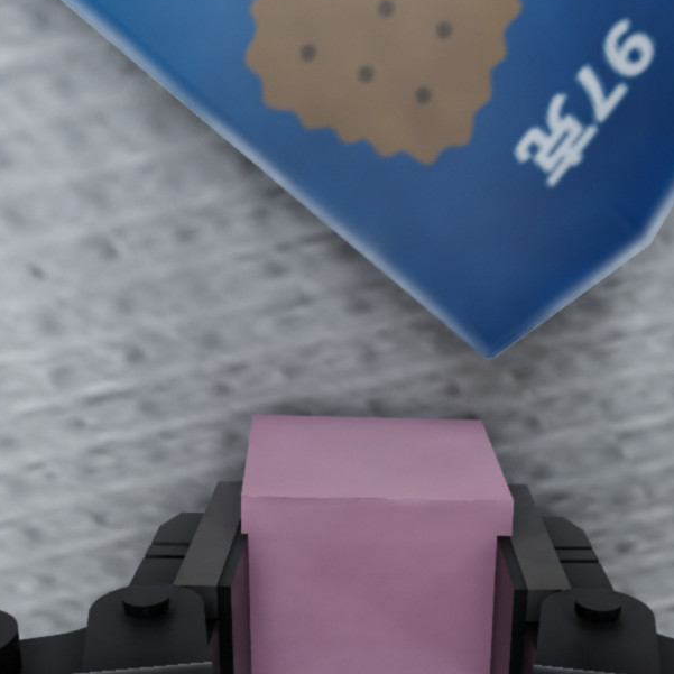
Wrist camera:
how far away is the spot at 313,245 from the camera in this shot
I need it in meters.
0.159 meters.

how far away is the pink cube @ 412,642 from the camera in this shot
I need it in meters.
0.139 meters.

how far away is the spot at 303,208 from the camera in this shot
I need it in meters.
0.158 meters.

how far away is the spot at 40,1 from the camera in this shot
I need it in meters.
0.153 meters.

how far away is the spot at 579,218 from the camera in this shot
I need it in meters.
0.115 meters.

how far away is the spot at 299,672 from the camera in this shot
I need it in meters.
0.140 meters.

